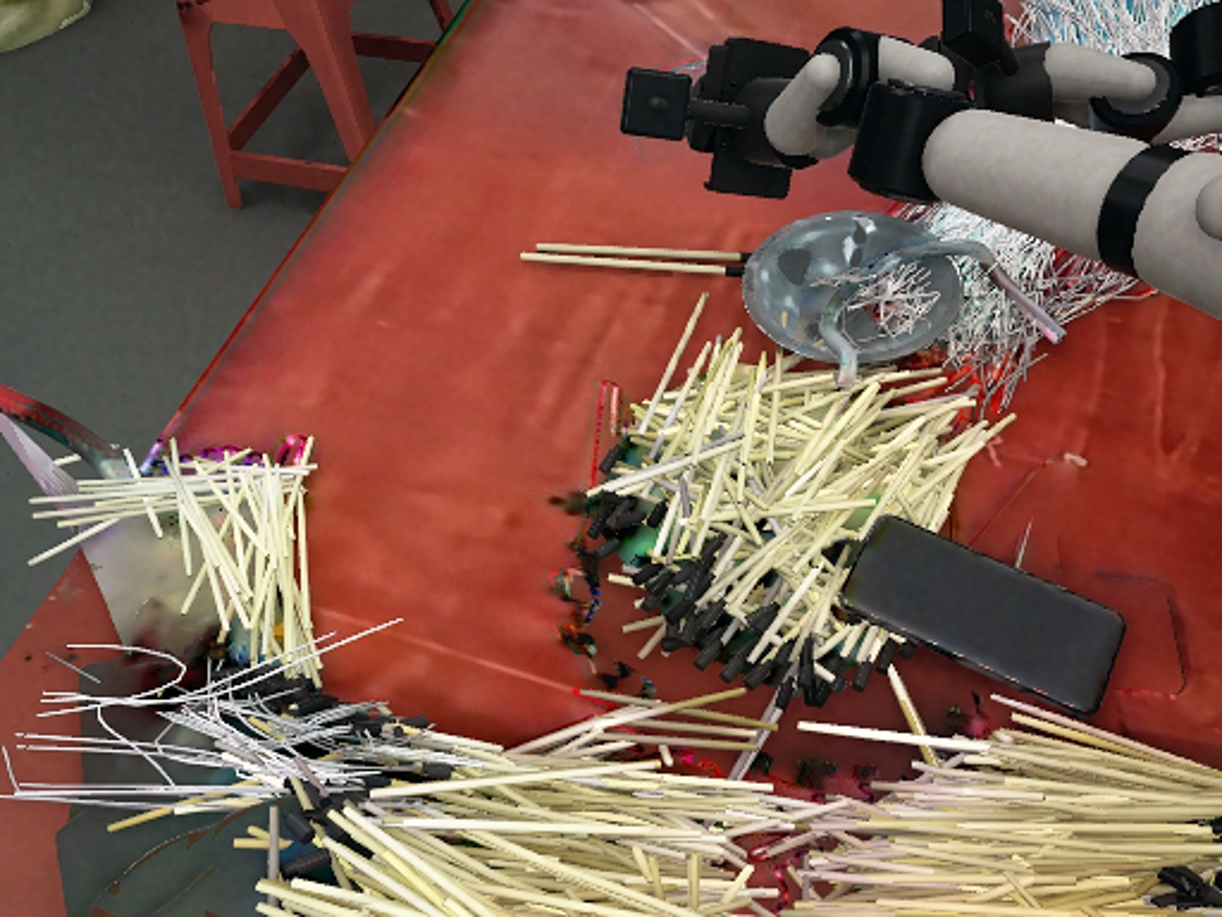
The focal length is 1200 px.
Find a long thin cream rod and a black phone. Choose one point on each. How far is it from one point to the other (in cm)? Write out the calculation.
Long thin cream rod: at (621, 263), depth ~ 103.7 cm
Black phone: at (939, 588), depth ~ 79.2 cm
Gap in the image plane ~ 32.7 cm
Depth gap = 103.7 - 79.2 = 24.5 cm
Distance = sqrt(gap in the image plane**2 + depth gap**2) = sqrt(32.7**2 + 24.5**2) = 40.9 cm
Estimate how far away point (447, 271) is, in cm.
106.7
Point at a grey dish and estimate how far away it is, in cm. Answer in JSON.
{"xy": [824, 251], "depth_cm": 100.4}
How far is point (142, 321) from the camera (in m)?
2.044
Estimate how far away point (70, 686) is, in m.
0.839
